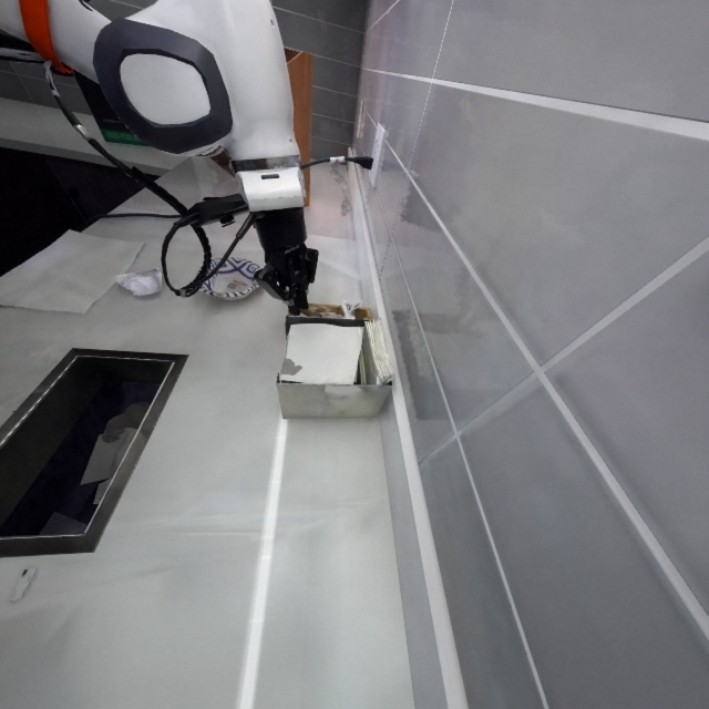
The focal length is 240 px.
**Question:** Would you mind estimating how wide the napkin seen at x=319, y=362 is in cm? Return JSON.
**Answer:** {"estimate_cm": 11.3}

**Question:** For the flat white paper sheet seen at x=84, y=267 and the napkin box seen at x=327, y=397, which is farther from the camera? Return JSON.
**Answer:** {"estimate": "flat white paper sheet"}

